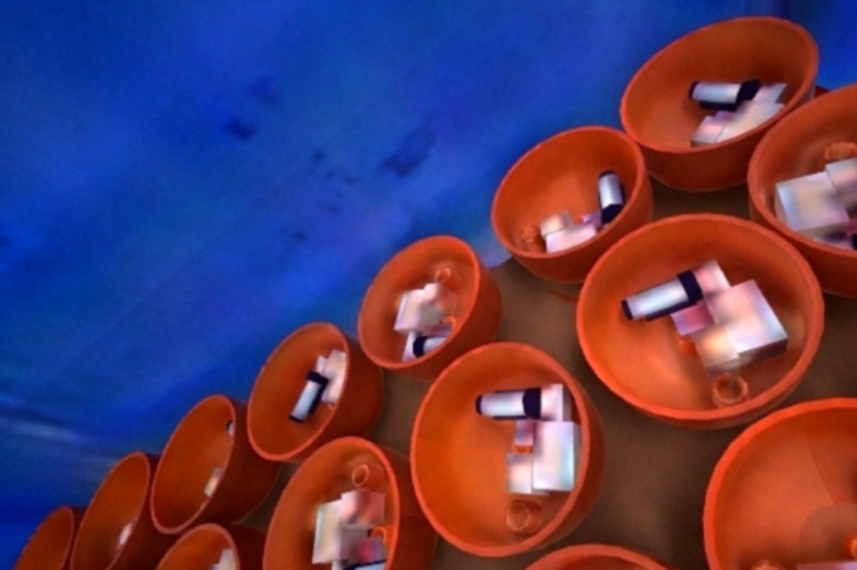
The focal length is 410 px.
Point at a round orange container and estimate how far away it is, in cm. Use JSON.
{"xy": [575, 194], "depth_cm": 17.6}
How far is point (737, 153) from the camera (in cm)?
12.4
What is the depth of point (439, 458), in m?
0.134
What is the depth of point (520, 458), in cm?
12.1
